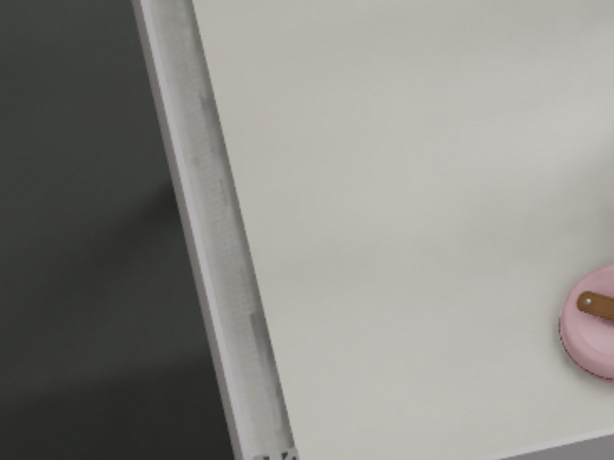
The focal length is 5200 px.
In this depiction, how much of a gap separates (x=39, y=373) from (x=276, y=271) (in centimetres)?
87.8

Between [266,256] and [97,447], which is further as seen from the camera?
[97,447]

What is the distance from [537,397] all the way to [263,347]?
247mm

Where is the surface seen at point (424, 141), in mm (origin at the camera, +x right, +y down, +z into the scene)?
(103, -78, 4588)

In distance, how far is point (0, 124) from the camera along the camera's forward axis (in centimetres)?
551.9

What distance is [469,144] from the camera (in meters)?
4.582

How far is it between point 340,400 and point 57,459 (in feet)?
2.956

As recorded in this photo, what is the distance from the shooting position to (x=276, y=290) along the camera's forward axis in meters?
4.527

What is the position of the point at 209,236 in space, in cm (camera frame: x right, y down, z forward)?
(-8.5, 0.6, 457.3)

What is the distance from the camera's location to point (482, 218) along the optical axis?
14.912ft

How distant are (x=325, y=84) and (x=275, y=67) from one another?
49 millimetres

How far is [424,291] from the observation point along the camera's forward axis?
4.515 meters

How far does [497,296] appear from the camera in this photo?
14.784ft

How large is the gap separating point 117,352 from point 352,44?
823 mm

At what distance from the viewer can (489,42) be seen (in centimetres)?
463.1

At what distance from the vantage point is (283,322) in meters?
4.512

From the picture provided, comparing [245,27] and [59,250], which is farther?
[59,250]

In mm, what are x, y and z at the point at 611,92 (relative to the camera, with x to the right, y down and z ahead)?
(269, -121, 4596)

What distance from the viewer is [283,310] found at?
177.85 inches

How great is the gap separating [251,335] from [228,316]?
28 millimetres
